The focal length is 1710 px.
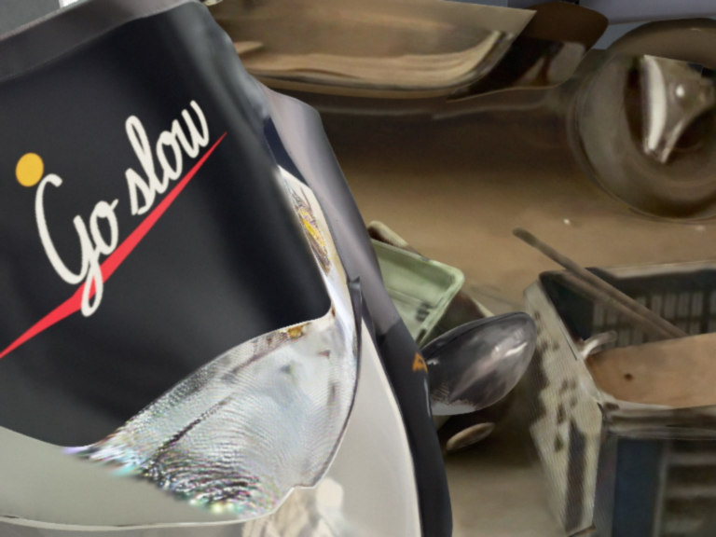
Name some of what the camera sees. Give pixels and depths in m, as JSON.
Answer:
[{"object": "stick", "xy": [604, 285], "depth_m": 2.643}, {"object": "glossy motorcycle accessory", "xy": [468, 354], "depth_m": 1.098}]

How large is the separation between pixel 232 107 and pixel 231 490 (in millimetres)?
231

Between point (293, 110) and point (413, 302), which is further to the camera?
point (413, 302)

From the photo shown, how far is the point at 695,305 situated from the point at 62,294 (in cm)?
208.5

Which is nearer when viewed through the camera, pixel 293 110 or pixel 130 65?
pixel 130 65

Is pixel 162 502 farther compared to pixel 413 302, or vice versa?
pixel 413 302

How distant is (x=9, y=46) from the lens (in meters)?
0.890

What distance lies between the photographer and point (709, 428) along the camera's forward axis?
2.390m

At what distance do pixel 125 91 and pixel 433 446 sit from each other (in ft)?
0.899

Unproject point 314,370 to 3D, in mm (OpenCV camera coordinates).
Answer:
(-22, 53, 882)

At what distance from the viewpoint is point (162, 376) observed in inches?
33.20

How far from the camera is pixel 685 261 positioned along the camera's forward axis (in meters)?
2.771

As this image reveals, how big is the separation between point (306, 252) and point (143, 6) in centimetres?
16.2

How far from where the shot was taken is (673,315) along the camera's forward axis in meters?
2.809

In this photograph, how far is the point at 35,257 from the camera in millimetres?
846

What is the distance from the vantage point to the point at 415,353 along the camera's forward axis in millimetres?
1008

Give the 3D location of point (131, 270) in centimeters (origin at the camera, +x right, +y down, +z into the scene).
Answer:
(-11.2, 0.1, 85.2)

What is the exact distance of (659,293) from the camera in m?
2.784
